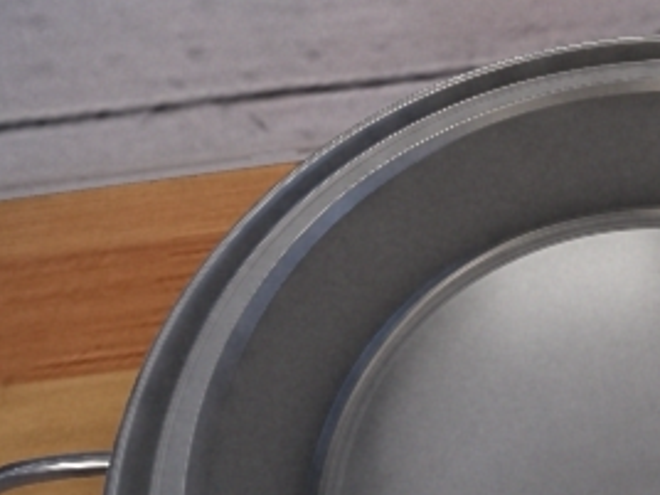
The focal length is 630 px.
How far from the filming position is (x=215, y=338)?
0.238 ft

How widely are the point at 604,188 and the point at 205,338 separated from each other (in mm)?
64

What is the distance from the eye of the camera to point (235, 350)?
2.85 inches

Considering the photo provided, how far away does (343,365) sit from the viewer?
0.091 metres

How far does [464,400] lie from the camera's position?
85mm

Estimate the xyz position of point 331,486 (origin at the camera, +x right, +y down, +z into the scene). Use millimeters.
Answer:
(1, 31, 83)

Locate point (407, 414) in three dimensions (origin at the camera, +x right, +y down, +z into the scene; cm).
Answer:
(1.1, 2.3, 8.7)

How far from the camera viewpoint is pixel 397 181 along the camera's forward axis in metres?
0.087

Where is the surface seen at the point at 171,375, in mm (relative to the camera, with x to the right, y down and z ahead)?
(-14, 13, 69)

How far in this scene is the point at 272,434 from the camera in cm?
7.7

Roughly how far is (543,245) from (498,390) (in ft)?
0.094

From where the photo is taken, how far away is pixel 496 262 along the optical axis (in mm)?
101

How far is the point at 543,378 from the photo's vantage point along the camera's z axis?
8.3 centimetres

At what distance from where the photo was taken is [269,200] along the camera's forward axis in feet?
0.266
